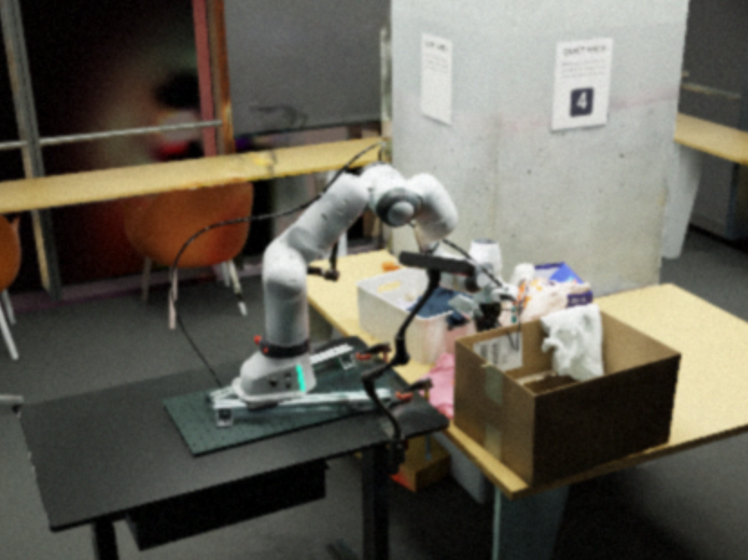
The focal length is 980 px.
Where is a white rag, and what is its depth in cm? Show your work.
Pixel: (580, 329)
Edges: (569, 309), (574, 379)
Apparent size = √((574 - 569)² + (379 - 309)²) = 70 px
Actual size ≈ 20.2 cm
Depth = focal length × actual size / apparent size = 980 × 20.2 / 70 = 282.8 cm
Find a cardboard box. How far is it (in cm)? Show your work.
Pixel: (521, 398)
Edges: (453, 422), (678, 369)
Apparent size = √((678 - 453)² + (422 - 369)²) = 231 px
Actual size ≈ 60.8 cm
Depth = focal length × actual size / apparent size = 980 × 60.8 / 231 = 257.9 cm
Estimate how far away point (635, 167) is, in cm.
340.3
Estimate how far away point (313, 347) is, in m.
2.97
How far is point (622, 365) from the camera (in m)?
2.73
